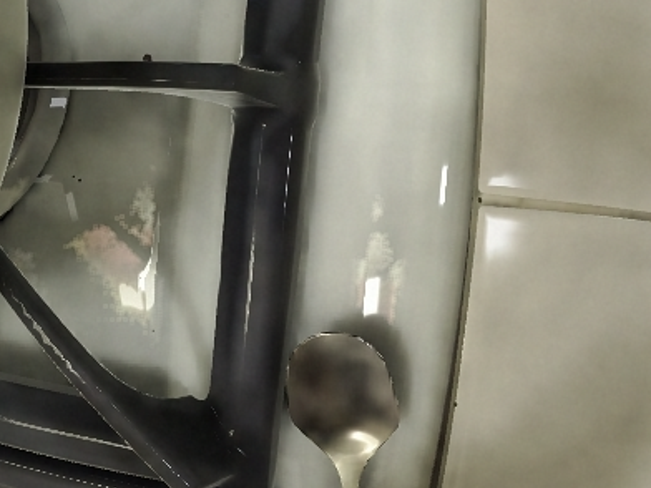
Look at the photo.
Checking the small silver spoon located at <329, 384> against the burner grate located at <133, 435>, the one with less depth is the burner grate.
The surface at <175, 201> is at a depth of 0.170 m.
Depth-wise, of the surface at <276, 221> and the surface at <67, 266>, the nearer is the surface at <276, 221>.
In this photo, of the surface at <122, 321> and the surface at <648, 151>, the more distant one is the surface at <122, 321>.
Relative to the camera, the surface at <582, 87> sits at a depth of 0.134 m.
